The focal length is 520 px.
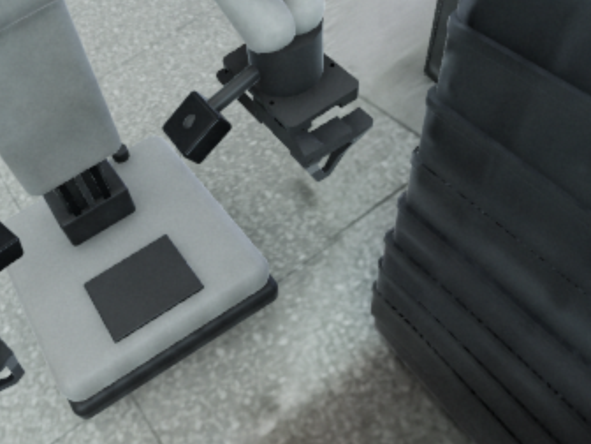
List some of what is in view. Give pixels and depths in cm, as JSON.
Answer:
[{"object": "black crate", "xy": [530, 275], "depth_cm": 64.6}]

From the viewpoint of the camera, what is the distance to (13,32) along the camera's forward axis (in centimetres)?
53.5

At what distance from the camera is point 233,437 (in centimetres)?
102.4

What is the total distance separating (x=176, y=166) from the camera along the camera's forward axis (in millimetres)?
1146

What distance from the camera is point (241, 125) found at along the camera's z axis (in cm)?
146.8

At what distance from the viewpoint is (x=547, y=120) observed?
513mm

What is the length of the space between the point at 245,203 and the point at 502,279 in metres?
0.74

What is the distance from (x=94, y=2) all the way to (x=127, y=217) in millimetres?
1164

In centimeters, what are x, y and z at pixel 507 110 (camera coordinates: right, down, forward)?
(17.7, -10.0, 54.2)

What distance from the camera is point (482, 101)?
55.9 centimetres

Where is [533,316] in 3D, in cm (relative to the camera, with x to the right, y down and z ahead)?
(25.0, 10.7, 67.9)

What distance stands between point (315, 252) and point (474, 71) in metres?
0.75

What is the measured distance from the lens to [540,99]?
0.51 meters

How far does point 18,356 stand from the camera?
3.581ft
